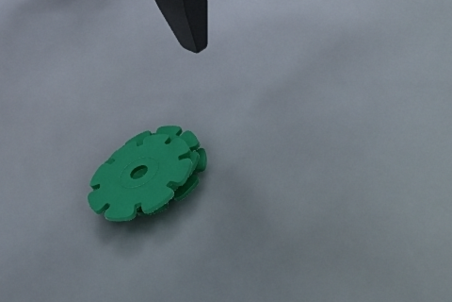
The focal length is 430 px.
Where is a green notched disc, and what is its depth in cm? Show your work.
Pixel: (129, 162)
Edge pixels: (92, 209), (188, 145)
Span in the image = √((188 − 92)² + (209 − 145)²) = 115 px
True span ≈ 3.3 cm
Depth = focal length × true span ÷ span in the image = 430 × 3.3 ÷ 115 = 12.3 cm
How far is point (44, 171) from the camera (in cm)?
16.0
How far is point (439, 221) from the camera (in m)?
0.098
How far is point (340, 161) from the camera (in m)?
0.121
